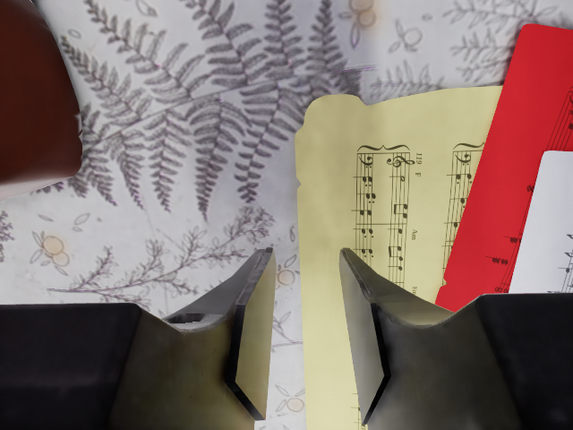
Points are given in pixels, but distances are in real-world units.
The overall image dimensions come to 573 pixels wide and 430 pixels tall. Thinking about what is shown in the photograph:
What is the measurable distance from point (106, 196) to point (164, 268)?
0.04 meters

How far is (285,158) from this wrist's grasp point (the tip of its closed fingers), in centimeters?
4.0

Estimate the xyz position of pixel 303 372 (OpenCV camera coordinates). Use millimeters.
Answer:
(9, 83, 189)

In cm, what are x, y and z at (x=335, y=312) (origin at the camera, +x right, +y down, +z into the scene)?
(2.4, 4.8, 17.6)

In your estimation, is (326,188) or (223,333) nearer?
(223,333)

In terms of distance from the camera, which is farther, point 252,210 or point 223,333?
point 252,210

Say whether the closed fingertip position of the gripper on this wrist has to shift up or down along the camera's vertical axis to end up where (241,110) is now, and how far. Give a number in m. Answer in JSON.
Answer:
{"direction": "up", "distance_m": 0.057}

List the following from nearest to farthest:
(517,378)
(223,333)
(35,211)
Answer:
1. (517,378)
2. (223,333)
3. (35,211)

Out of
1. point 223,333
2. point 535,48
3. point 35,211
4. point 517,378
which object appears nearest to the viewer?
point 517,378

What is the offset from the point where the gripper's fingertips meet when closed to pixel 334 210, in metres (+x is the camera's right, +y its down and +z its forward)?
(0.015, -0.014, 0.016)

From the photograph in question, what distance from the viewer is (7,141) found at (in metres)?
0.12

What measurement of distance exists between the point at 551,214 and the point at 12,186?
0.716 ft

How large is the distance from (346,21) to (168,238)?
0.12 meters

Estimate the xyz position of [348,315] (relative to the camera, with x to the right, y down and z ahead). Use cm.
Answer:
(2.3, 3.7, 13.1)

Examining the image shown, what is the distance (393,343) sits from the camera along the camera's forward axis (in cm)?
7.3

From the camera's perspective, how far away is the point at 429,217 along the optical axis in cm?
16.0

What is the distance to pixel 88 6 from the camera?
0.15 metres

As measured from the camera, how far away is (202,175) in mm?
162

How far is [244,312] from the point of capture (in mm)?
87

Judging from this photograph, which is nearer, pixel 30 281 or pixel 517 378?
pixel 517 378

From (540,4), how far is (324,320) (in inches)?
6.28

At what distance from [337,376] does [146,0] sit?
19.5cm

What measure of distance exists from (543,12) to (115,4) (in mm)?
169

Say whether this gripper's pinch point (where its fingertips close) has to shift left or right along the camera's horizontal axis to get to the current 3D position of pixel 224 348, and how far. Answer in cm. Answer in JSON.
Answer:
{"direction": "left", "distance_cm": 2.0}

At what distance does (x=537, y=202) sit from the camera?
0.503 feet

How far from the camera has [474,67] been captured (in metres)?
0.14

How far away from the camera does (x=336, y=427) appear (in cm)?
19.5
